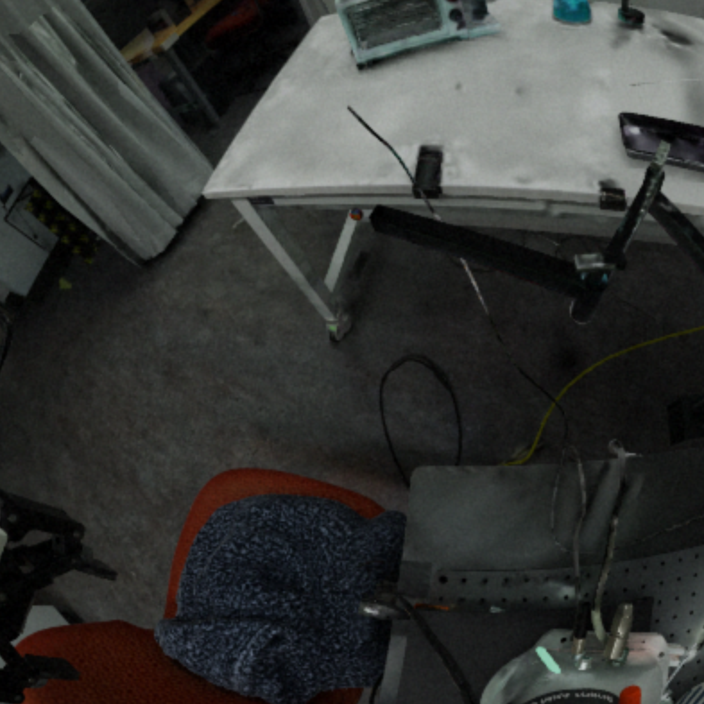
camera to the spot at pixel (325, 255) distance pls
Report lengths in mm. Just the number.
1677
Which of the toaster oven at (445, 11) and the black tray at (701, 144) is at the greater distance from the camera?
toaster oven
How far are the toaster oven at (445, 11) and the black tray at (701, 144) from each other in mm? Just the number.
668
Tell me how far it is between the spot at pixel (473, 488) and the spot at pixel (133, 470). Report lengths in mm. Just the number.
1565
